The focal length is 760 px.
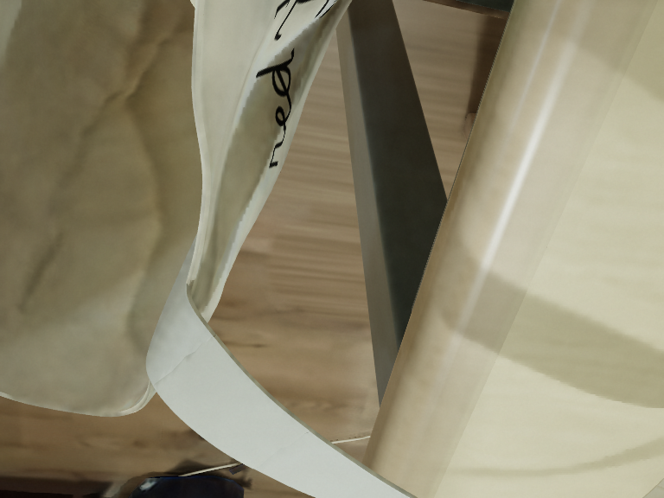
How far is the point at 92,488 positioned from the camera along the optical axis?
1642 mm

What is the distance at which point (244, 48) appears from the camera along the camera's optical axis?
18.7cm

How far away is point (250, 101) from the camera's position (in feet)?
0.785

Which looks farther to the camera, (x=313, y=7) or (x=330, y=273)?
(x=330, y=273)

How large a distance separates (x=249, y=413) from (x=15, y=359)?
9.9cm

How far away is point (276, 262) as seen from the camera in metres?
1.263

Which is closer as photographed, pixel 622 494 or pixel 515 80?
pixel 515 80

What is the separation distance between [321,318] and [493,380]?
3.466 ft

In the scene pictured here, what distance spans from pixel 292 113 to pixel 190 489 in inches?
56.59

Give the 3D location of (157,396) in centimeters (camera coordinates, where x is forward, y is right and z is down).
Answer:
(146.2, -33.3, 28.2)

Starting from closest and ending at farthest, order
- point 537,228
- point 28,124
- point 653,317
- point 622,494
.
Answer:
1. point 537,228
2. point 653,317
3. point 28,124
4. point 622,494

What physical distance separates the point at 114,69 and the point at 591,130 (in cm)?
23.1

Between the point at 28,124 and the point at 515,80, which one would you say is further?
the point at 28,124

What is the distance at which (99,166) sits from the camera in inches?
12.51

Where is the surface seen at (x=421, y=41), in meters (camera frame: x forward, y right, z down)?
(1.029, 0.121, -0.279)

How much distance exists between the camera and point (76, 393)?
25.0 cm

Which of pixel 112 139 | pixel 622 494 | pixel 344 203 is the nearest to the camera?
pixel 112 139

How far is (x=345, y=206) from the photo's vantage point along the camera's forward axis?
3.927 ft

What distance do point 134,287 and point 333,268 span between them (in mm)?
999

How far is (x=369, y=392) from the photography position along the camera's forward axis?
148.1 cm

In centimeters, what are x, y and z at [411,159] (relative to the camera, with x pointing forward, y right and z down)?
(54.2, 5.7, -6.4)

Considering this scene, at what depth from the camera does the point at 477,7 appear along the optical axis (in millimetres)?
552

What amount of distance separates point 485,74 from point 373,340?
70.1 cm
